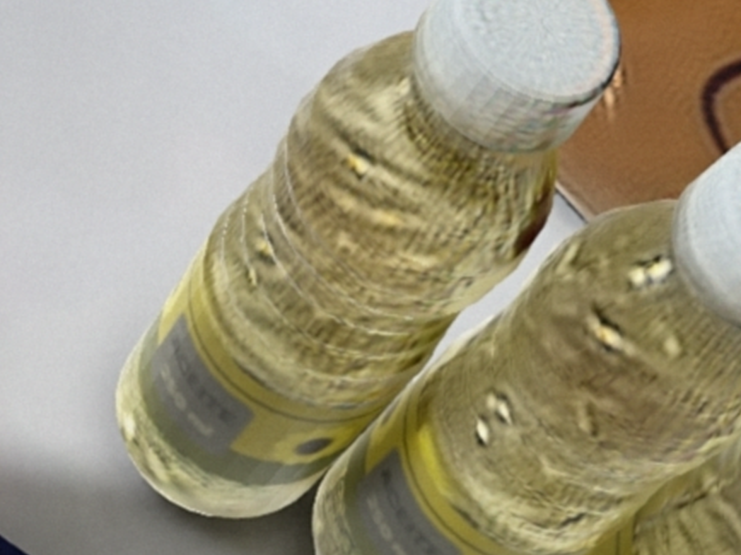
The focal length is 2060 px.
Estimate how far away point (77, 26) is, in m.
0.480
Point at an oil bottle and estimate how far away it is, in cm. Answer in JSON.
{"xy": [540, 393], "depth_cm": 35.9}
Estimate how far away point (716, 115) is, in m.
0.468
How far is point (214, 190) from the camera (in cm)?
47.9
